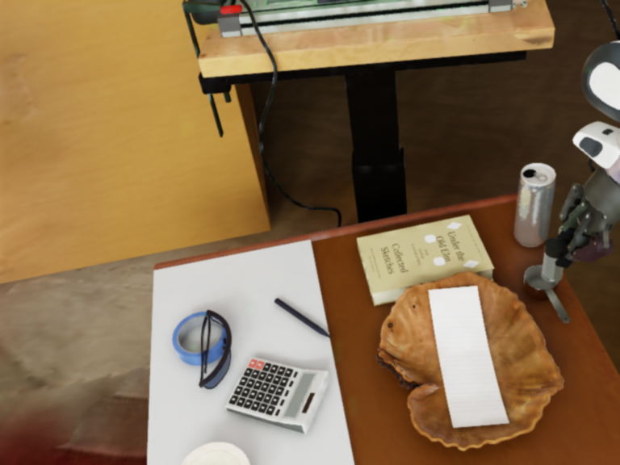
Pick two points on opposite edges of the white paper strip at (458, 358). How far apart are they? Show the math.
Actual size ≈ 7.8 cm
Edge pixels: (440, 362), (489, 352)
Size in the image = sqrt((489 - 440)^2 + (362 - 352)^2) = 50 px
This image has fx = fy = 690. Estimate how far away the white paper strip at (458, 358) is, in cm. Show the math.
Distance = focal length * actual size / size in the image = 690 * 7.8 / 50 = 107.6 cm
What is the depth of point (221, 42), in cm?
127.3
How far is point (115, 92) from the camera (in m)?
1.596
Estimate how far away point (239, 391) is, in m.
1.049
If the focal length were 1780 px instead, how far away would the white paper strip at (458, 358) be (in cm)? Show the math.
Distance = focal length * actual size / size in the image = 1780 * 7.8 / 50 = 277.7 cm
